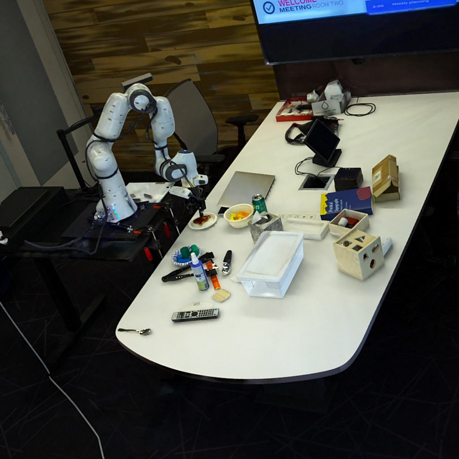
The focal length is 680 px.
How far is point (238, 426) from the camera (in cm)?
331.9
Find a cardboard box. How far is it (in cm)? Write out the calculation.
Location: (383, 186)
Edges: (372, 179), (398, 177)
Apparent size = √((398 - 372)² + (179 - 177)²) = 26 px
Actual size ≈ 12.8 cm
Depth = focal length × actual size / apparent size = 680 × 12.8 / 26 = 334.8 cm
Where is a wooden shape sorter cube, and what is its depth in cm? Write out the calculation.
Location: (352, 258)
Edges: (338, 269), (380, 237)
Apparent size = √((380 - 338)² + (269 - 237)²) = 53 px
Actual size ≈ 23.2 cm
Depth = focal length × actual size / apparent size = 680 × 23.2 / 53 = 297.7 cm
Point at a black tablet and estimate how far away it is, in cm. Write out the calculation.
Location: (318, 139)
Edges: (313, 163), (332, 131)
Apparent size = √((332 - 313)² + (163 - 131)²) = 37 px
Actual size ≈ 20.5 cm
Depth = focal length × actual size / apparent size = 680 × 20.5 / 37 = 376.8 cm
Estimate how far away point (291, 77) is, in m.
4.406
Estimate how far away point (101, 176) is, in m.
3.212
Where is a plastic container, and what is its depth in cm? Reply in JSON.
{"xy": [282, 244], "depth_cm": 295.4}
